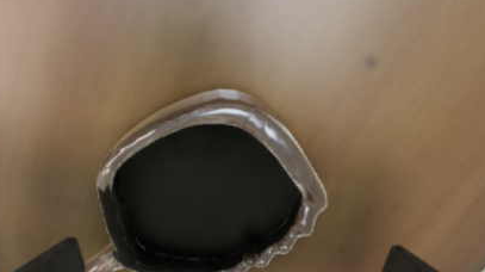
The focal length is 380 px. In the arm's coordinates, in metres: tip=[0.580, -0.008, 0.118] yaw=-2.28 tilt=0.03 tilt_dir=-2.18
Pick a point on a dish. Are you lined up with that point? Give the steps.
Dish: at (173, 192)
Spot straight below the gripper: (233, 212)
Error right in the picture ≈ -0.021 m
Error up in the picture ≈ 0.009 m
Picture right, in the arm's axes = (cos(yaw), sin(yaw)) = (cos(-2.28), sin(-2.28)) = (-0.651, -0.759)
Picture up, in the arm's axes = (-sin(yaw), cos(yaw)) = (0.759, -0.651)
Move = error right × picture right + error up × picture up = -0.021 × (-0.651, -0.759) + 0.009 × (0.759, -0.651) = (0.021, 0.010) m
Goal = tip + move = (0.580, -0.008) + (0.021, 0.010) = (0.601, 0.002) m
Length of the move = √(0.021² + 0.010²) = 0.023 m
Lined up (within 0.02 m)? 0.023 ≥ 0.02, so no
